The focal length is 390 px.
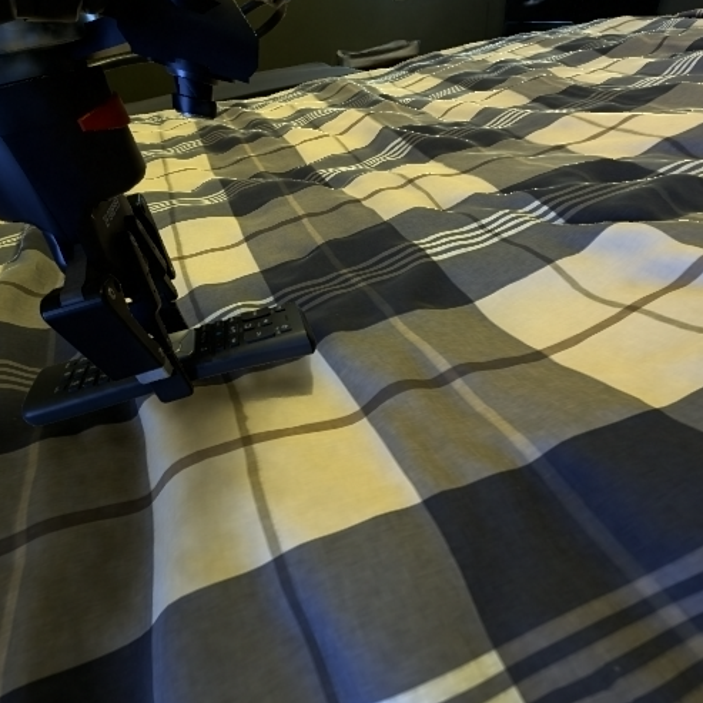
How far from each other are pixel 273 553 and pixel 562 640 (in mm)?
121

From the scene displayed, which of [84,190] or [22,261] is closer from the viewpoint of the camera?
[84,190]

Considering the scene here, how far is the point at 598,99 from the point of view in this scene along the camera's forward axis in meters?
0.69

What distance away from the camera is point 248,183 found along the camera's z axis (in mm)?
571

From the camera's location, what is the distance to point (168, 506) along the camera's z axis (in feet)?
0.69

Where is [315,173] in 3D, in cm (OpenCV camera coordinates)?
(-5.8, -28.0, 61.5)

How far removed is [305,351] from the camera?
263 millimetres

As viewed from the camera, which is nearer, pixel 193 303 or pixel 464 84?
pixel 193 303

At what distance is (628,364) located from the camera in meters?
0.25

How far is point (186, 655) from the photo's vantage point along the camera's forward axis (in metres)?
0.15

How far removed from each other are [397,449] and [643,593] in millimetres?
117

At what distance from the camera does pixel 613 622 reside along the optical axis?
0.16m

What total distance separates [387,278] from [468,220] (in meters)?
0.12

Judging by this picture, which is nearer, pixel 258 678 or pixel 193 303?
pixel 258 678

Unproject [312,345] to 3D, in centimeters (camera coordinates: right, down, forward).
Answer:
(-2.7, -0.4, 26.3)

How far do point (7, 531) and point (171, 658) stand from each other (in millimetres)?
135

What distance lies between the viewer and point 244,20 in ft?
0.43

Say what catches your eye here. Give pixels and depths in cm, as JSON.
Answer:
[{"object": "remote control", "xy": [250, 330], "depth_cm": 26.8}]
